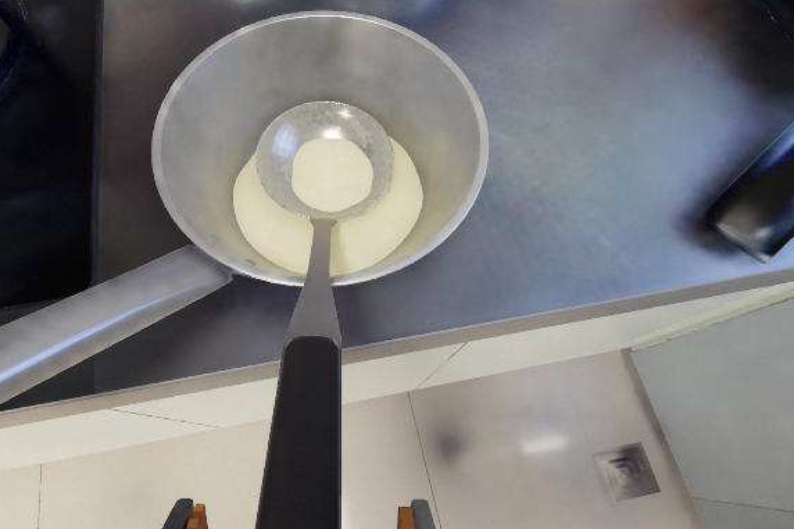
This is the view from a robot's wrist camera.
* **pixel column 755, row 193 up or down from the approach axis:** up
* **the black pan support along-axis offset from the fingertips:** 29 cm
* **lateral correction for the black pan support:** left 24 cm
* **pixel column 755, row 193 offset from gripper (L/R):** right 27 cm
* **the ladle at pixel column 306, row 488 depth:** 11 cm
